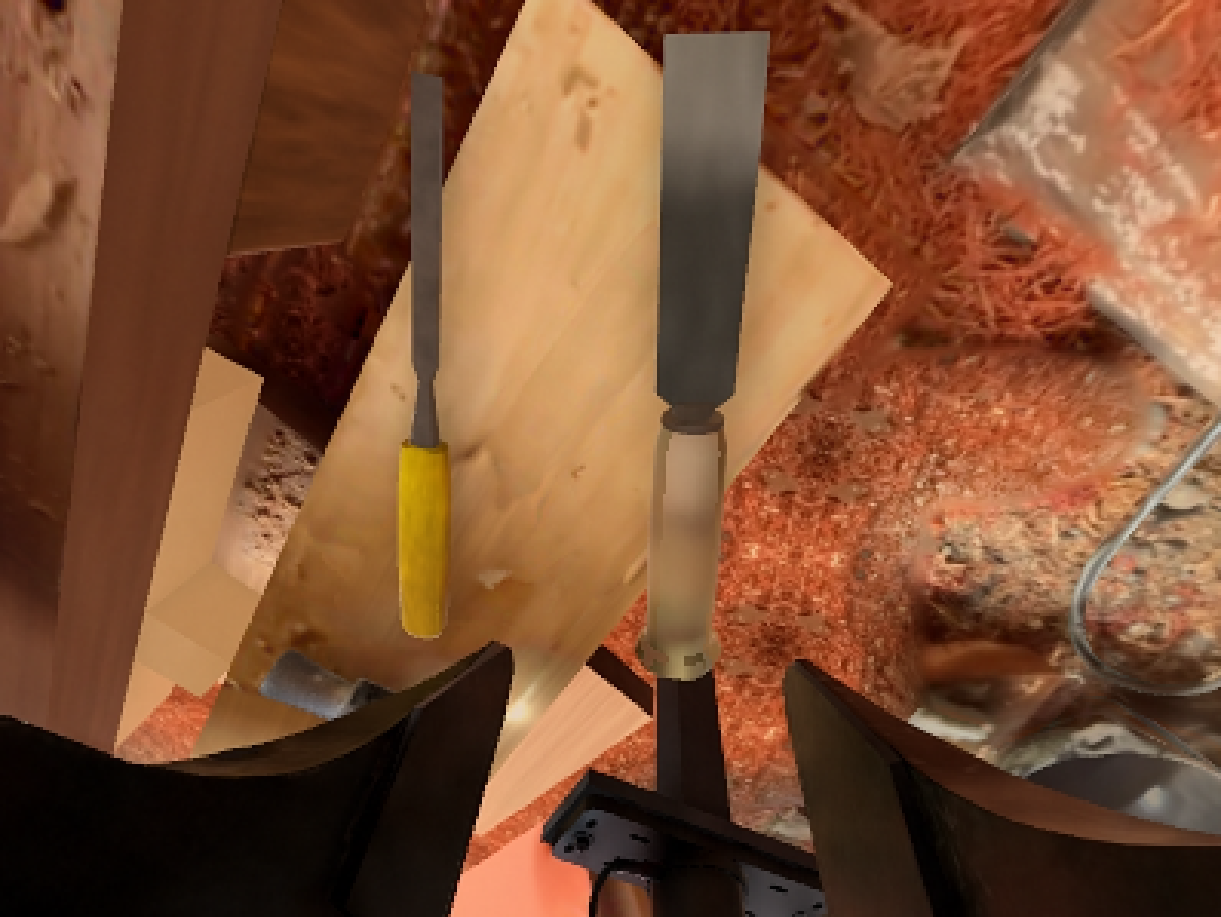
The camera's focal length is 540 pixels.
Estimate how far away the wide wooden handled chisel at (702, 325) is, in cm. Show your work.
Actual span ~ 24.9 cm
Edge pixels: (687, 680), (716, 33)
Span in the image = sqrt((716 - 687)**2 + (680 - 33)**2) = 648 px
Distance = focal length * actual span / span in the image = 540 * 24.9 / 648 = 20.8 cm
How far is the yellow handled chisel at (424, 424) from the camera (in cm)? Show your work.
Actual span ~ 23.7 cm
Edge pixels: (424, 74), (424, 637)
Span in the image = 637 - 74 = 563 px
Distance = focal length * actual span / span in the image = 540 * 23.7 / 563 = 22.7 cm
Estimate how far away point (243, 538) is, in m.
0.521
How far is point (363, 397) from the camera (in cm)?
24.1
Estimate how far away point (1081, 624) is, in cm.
56.3
